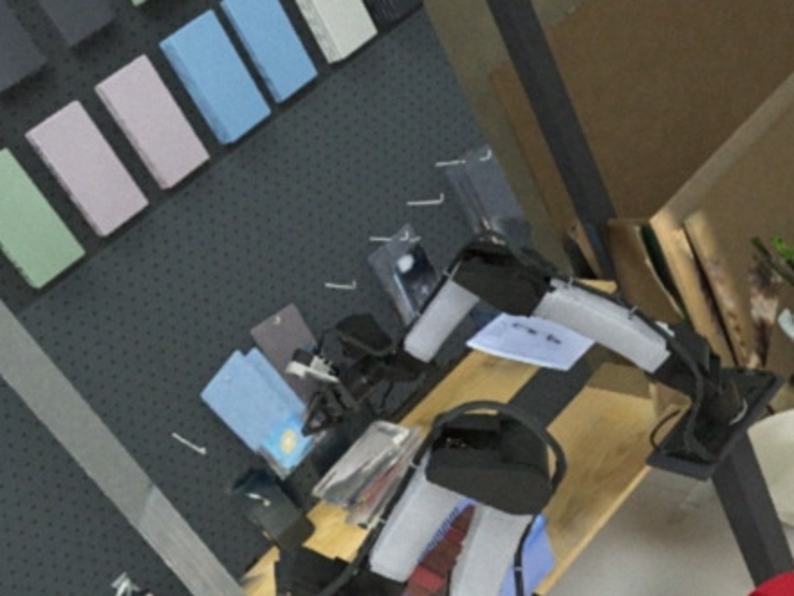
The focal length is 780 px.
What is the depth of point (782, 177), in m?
1.49
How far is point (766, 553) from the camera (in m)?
1.27
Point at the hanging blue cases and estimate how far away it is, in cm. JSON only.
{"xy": [251, 391], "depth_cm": 131.3}
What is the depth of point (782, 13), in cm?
181.1
